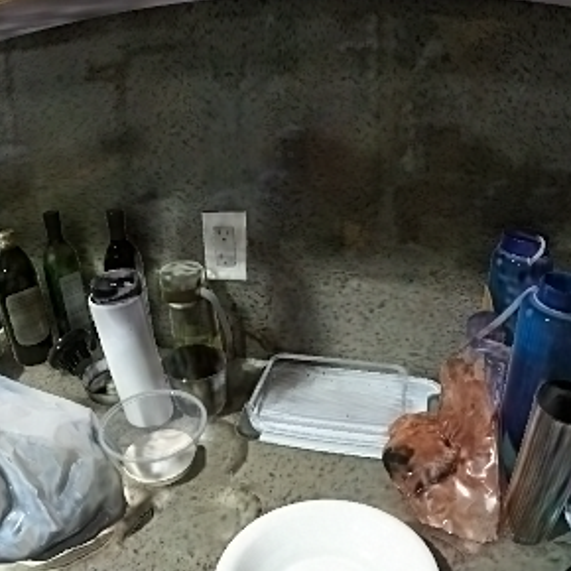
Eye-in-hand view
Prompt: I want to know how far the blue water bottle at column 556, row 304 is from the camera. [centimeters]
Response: 47.3 centimeters from the camera.

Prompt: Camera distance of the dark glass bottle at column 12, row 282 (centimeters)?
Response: Depth: 79.5 centimeters.

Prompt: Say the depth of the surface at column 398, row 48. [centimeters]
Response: Roughly 61.9 centimeters from the viewpoint.

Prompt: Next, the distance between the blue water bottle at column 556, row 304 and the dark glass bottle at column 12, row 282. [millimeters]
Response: 805 millimeters or so.

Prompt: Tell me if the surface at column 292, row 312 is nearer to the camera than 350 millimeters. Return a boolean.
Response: false

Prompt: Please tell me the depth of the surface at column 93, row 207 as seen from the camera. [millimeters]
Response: About 833 millimeters from the camera.

